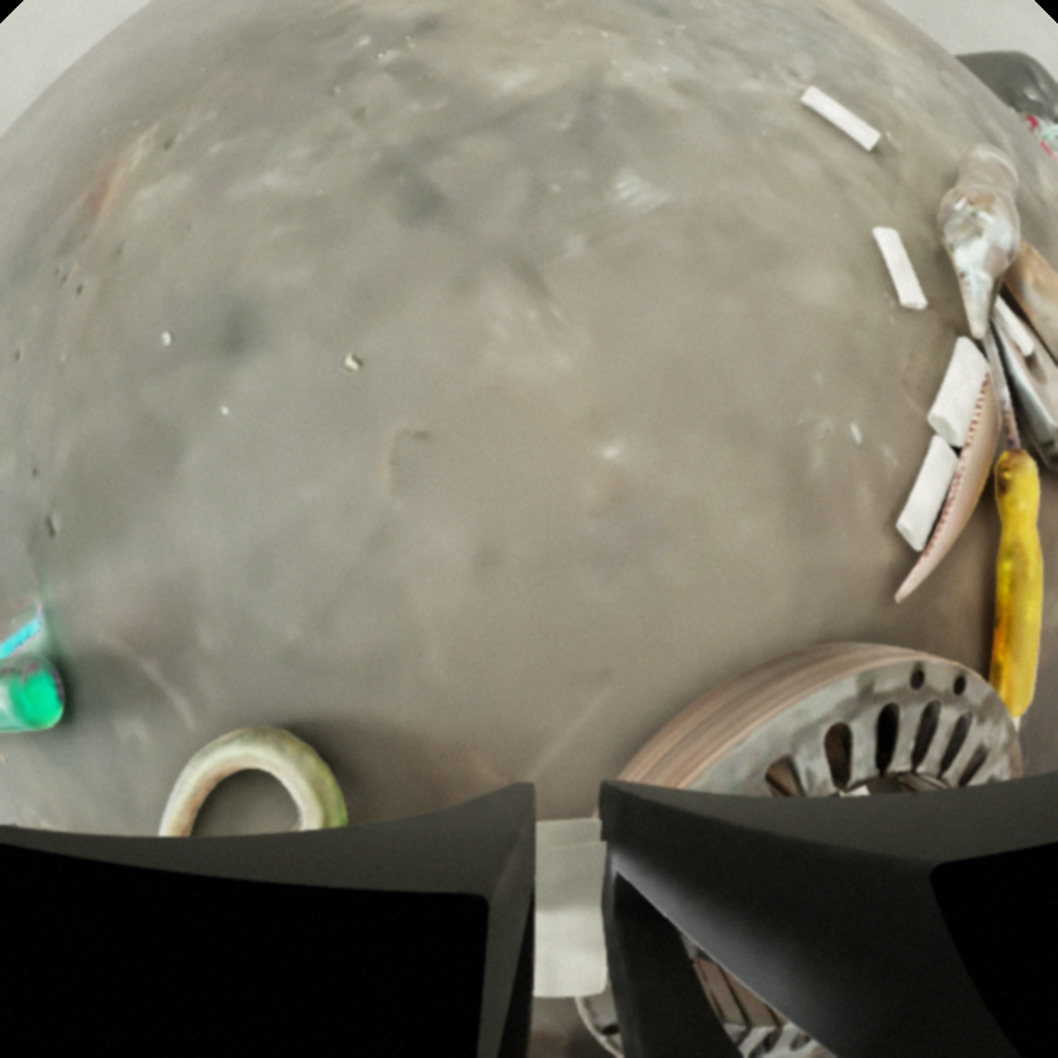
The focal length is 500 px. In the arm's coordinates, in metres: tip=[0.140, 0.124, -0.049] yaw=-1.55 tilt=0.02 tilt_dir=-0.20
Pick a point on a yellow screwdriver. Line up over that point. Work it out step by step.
Yellow screwdriver: pixel (1012, 490)
Going straight down, the gripper lands at: (550, 724)
Gap right in the image ≈ 0.136 m
Gap up in the image ≈ 0.054 m
Image right, in the arm's axes = (cos(yaw), sin(yaw)) = (cos(-1.55), sin(-1.55)) = (0.021, -1.000)
Image up, in the arm's axes = (-sin(yaw), cos(yaw)) = (1.000, 0.021)
Move = gap right · image right + gap up · image up = 0.136 · (0.021, -1.000) + 0.054 · (1.000, 0.021) = (0.057, -0.135) m
Target = tip + move = (0.140, 0.124) + (0.057, -0.135) = (0.197, -0.011) m
Length of the move = √(0.057² + (-0.135)²) = 0.147 m
Lined up before moving (within 0.02 m)? 0.147 ≥ 0.02, so no
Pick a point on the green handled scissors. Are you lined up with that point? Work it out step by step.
Green handled scissors: pixel (318, 812)
Going straight down, the gripper lands at: (550, 724)
Gap right in the image ≈ -0.051 m
Gap up in the image ≈ -0.020 m
Image right, in the arm's axes = (cos(yaw), sin(yaw)) = (cos(-1.55), sin(-1.55)) = (0.021, -1.000)
Image up, in the arm's axes = (-sin(yaw), cos(yaw)) = (1.000, 0.021)
Move = gap right · image right + gap up · image up = -0.051 · (0.021, -1.000) + (-0.020) · (1.000, 0.021) = (-0.021, 0.051) m
Target = tip + move = (0.140, 0.124) + (-0.021, 0.051) = (0.119, 0.175) m
Length of the move = √((-0.021)² + 0.051²) = 0.055 m
Lined up (within 0.02 m)? 0.055 ≥ 0.02, so no
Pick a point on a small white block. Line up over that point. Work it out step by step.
Small white block: pixel (926, 506)
Going straight down, the gripper lands at: (550, 724)
Gap right in the image ≈ 0.103 m
Gap up in the image ≈ 0.050 m
Image right, in the arm's axes = (cos(yaw), sin(yaw)) = (cos(-1.55), sin(-1.55)) = (0.021, -1.000)
Image up, in the arm's axes = (-sin(yaw), cos(yaw)) = (1.000, 0.021)
Move = gap right · image right + gap up · image up = 0.103 · (0.021, -1.000) + 0.050 · (1.000, 0.021) = (0.052, -0.102) m
Target = tip + move = (0.140, 0.124) + (0.052, -0.102) = (0.192, 0.022) m
Length of the move = √(0.052² + (-0.102)²) = 0.114 m
Lined up before moving (within 0.02 m)? 0.114 ≥ 0.02, so no
